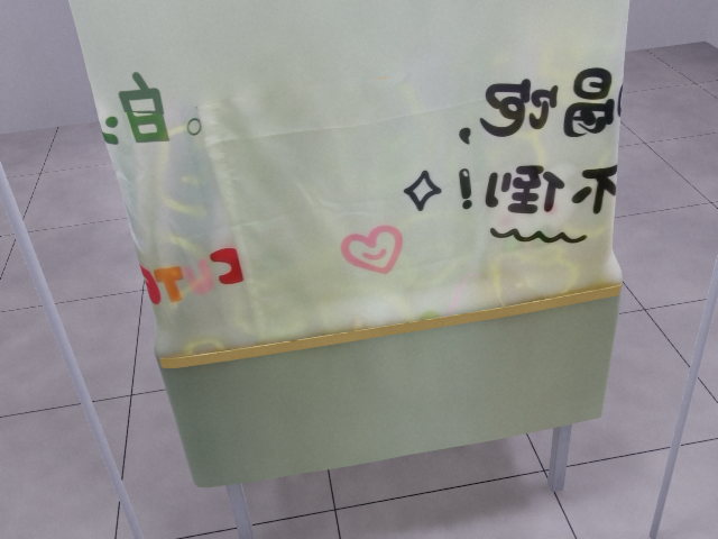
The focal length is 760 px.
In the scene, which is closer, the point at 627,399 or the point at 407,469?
the point at 407,469

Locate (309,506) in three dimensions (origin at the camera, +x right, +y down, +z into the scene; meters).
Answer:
(-0.138, 0.658, 2.101)

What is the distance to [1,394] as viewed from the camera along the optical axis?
2564mm

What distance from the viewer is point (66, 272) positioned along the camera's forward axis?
314.7 centimetres

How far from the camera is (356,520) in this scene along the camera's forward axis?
205.5 cm

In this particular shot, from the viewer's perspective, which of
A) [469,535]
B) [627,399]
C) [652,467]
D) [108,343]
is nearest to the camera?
[469,535]

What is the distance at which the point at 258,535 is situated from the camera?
2.038 meters

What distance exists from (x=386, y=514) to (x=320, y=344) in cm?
73.8

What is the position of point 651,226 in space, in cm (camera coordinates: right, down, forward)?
(120.3, -17.8, 312.2)

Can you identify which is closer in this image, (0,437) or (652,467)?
(652,467)

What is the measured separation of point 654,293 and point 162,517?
1.850 m

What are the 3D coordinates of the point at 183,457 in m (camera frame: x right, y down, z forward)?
(-0.528, 0.565, 2.280)

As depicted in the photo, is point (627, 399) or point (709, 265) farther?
point (709, 265)

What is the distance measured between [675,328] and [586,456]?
2.267ft

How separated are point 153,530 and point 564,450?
113.2cm

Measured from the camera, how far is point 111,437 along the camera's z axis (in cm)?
236.8

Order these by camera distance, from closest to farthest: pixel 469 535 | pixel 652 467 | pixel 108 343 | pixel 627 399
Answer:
pixel 469 535 < pixel 652 467 < pixel 627 399 < pixel 108 343

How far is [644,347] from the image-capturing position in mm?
2532

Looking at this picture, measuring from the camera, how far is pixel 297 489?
215.4 centimetres

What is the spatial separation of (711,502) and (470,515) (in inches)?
25.28

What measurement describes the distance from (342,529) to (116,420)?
859 mm

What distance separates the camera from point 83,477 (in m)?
2.243

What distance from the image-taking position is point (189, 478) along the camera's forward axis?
7.256 ft
